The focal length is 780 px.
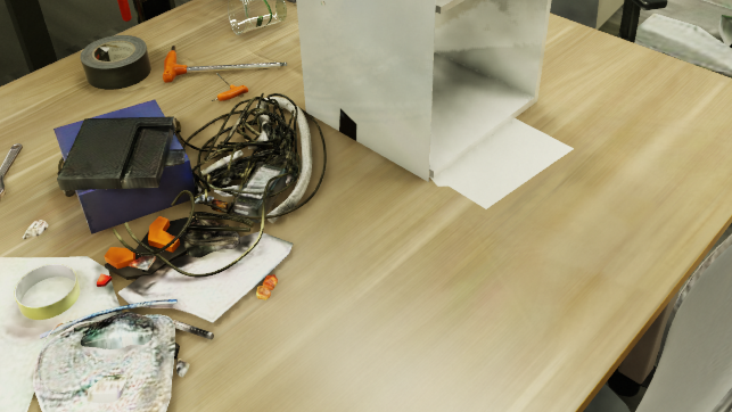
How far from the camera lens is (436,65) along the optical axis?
1503 mm

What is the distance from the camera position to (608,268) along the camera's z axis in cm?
112.2

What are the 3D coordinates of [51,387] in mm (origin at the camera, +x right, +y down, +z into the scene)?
(-391, 225, 979)

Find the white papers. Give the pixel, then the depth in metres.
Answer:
(1,381), 0.998 metres

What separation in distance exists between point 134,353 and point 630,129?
900mm

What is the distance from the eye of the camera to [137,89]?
1.50 meters

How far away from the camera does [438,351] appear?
3.351ft

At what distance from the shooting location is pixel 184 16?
5.604 ft

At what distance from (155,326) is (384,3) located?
55.5cm

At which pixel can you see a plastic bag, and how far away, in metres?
(89,377), 0.987 metres

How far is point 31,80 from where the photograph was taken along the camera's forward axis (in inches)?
60.16

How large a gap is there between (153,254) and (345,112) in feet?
1.38

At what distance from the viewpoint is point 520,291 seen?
1.09m

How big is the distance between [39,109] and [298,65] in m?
0.50

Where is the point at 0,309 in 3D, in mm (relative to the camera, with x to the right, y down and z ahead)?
(-508, 142, 1088)

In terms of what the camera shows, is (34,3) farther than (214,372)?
Yes

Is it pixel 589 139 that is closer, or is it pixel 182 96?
pixel 589 139

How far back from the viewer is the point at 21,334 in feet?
3.46

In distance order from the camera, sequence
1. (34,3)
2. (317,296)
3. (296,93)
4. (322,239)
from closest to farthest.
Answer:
(317,296) < (322,239) < (296,93) < (34,3)
